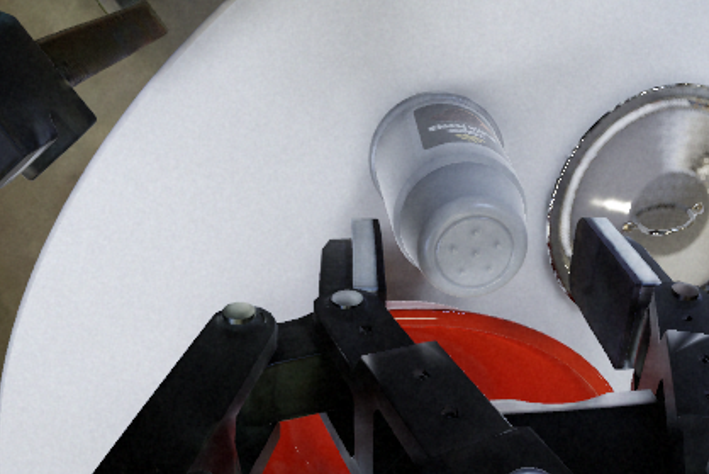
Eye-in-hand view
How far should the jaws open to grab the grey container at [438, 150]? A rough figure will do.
4cm
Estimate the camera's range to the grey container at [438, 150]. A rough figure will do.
18cm
